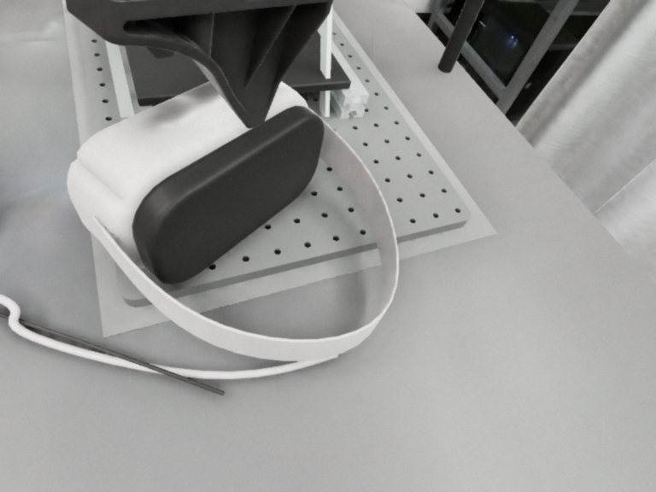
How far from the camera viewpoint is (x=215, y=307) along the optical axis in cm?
29.6

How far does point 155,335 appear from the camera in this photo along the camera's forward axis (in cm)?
27.8

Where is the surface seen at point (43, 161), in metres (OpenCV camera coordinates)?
(-0.240, -0.071, 0.344)

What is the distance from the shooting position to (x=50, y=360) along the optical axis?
0.257 metres

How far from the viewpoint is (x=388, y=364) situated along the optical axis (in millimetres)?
297

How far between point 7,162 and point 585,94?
1807mm

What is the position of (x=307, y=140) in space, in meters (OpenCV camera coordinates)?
(-0.015, -0.077, 0.298)

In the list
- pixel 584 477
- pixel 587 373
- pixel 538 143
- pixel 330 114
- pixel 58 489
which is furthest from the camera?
pixel 538 143

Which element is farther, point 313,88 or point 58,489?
point 313,88

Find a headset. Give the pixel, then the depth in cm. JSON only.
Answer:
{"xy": [183, 155], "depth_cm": 23.7}

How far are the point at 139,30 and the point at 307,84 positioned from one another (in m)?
0.291

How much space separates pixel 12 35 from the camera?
0.429 metres

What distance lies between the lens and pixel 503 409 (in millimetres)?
293

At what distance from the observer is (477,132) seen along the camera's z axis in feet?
1.582

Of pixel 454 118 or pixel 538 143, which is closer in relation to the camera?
pixel 454 118

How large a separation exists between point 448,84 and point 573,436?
42.3cm

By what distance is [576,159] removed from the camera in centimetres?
177.3

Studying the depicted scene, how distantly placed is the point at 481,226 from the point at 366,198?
13.3cm
